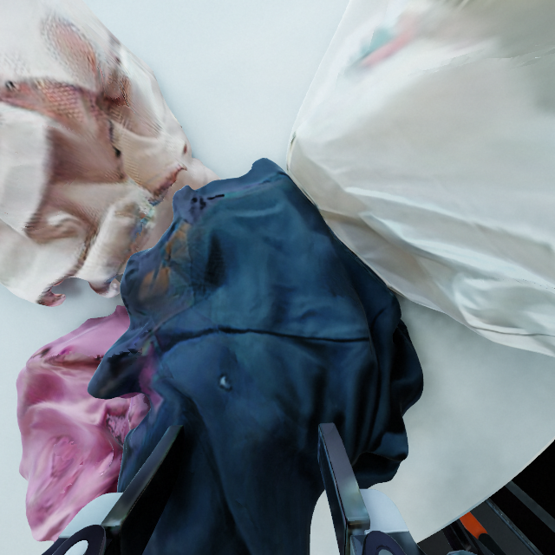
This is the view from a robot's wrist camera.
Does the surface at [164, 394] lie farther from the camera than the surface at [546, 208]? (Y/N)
Y
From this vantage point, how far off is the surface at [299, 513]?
9.5cm from the camera.
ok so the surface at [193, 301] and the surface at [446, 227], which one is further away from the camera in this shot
It would be the surface at [193, 301].
